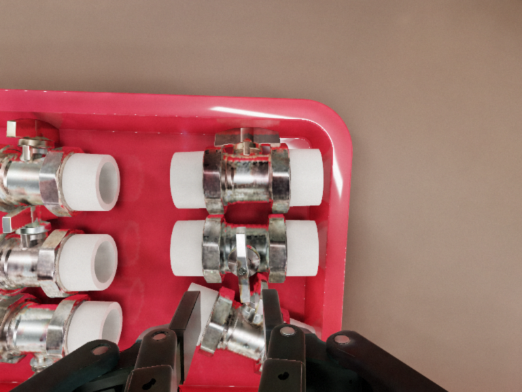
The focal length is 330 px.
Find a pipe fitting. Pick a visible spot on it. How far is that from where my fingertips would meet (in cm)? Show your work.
Where the fingertips would meet: pixel (234, 313), depth ~ 15.9 cm
Pipe fitting: pixel (271, 254), depth ~ 21.8 cm
Forward = object depth - fingertip depth = 21.8 - 15.9 = 5.9 cm
Right of the fingertips ~ 2.0 cm
Down from the fingertips ~ -1.8 cm
Distance = sqrt(forward**2 + right**2 + down**2) = sqrt(5.9**2 + 2.0**2 + (-1.8)**2) = 6.5 cm
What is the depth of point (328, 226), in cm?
23.7
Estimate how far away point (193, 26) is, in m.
0.248
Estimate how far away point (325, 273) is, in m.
0.242
